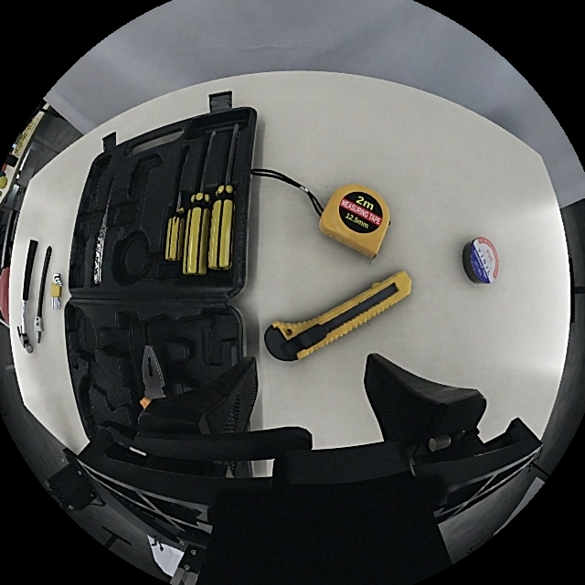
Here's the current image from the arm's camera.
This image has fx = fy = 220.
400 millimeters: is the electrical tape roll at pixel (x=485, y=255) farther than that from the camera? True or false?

false

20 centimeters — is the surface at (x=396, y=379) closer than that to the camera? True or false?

true

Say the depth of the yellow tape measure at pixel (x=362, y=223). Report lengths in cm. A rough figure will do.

approx. 17 centimeters

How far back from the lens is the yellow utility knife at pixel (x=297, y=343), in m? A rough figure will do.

approx. 0.19 meters

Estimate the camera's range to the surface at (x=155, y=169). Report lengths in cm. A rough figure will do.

approx. 18 centimeters

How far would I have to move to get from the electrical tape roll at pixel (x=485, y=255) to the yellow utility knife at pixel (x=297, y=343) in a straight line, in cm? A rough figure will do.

approx. 23 centimeters

